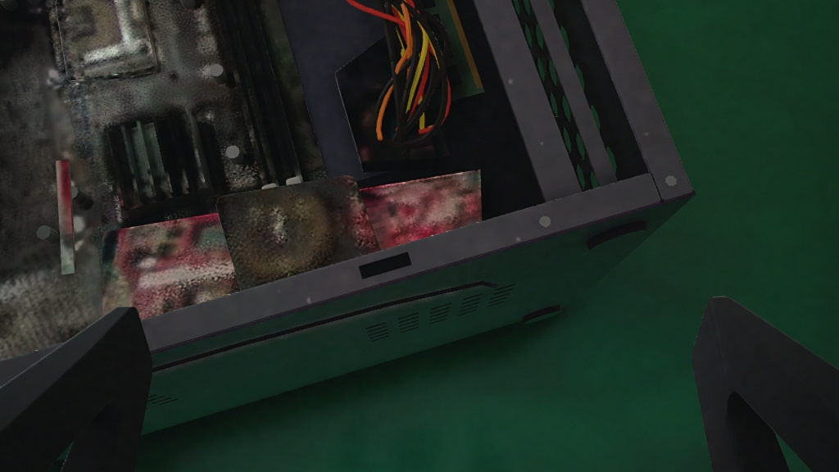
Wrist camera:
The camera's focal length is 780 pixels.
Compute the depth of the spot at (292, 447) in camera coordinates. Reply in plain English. About 35.8 cm.
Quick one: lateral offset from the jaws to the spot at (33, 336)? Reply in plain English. Approximately 17.0 cm left.
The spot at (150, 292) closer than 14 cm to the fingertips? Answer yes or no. no
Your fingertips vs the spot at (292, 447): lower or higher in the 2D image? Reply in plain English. The fingertips are higher in the 2D image.
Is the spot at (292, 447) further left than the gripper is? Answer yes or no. yes
